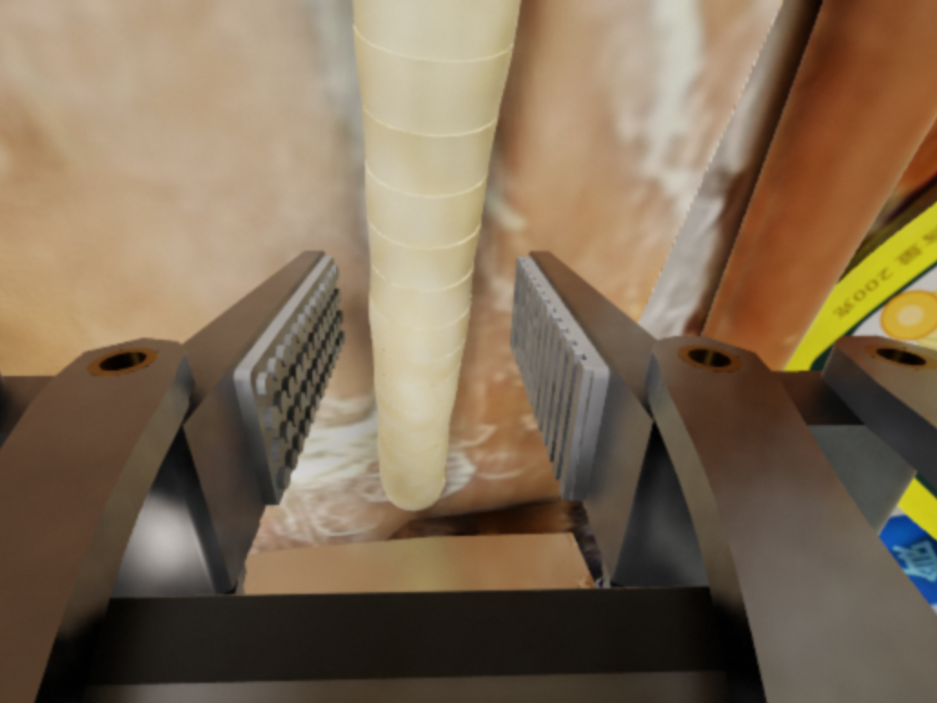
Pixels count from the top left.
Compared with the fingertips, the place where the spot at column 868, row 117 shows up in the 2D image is higher.
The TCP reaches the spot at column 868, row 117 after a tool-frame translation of 3.7 inches to the right, 1.5 inches up and 0.3 inches forward.
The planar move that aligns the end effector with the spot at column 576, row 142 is 1.3 inches to the right and 1.3 inches up.
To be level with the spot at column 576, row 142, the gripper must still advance 0.5 inches.
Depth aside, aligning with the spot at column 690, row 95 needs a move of 2.2 inches to the right and 1.7 inches up.
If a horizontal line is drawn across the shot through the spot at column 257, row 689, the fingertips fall above it.
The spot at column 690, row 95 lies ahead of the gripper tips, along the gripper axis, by 0.4 inches.
